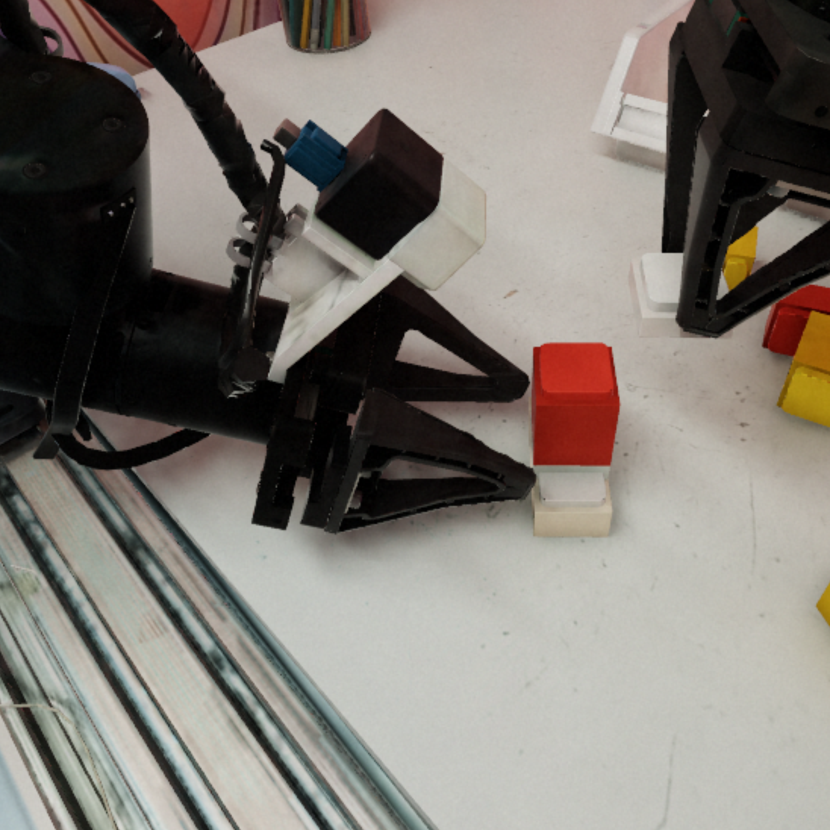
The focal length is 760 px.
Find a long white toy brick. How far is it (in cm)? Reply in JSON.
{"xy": [589, 517], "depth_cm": 31.2}
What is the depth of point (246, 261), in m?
0.25
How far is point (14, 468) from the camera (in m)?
0.37
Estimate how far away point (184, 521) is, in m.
0.34
